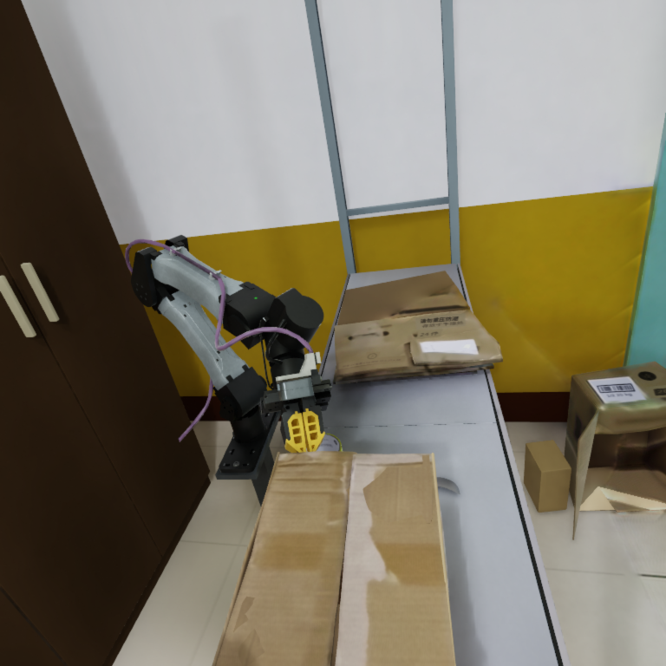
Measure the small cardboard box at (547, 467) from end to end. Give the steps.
Physical size ≈ 24.1 cm
Opposite edges: (547, 440), (547, 511)
Size in pixels = 511 - 440 = 71 px
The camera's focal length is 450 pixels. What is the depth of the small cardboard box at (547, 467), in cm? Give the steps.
Distance from the camera = focal length × physical size / size in pixels = 450 × 24.1 / 71 = 152.7 cm
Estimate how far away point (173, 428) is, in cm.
167.6
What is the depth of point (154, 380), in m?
1.59
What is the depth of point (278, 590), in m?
0.43
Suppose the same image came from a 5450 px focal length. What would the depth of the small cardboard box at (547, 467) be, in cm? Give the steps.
Distance from the camera = focal length × physical size / size in pixels = 5450 × 24.1 / 71 = 1849.9 cm
